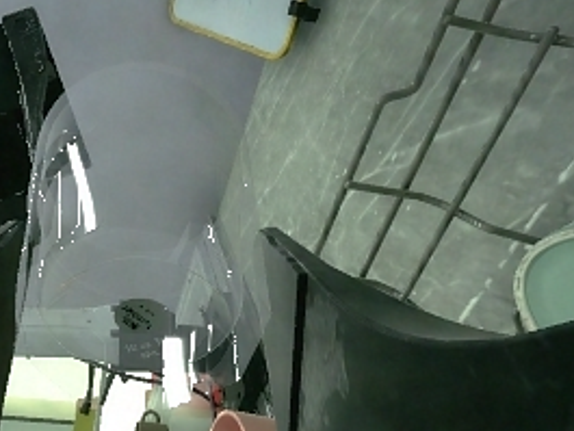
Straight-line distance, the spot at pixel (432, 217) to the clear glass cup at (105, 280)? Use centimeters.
30.4
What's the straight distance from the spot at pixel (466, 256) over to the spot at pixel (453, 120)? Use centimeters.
9.5
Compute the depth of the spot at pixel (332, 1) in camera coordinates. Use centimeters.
58.4
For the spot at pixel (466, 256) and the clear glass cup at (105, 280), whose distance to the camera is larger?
spot at pixel (466, 256)
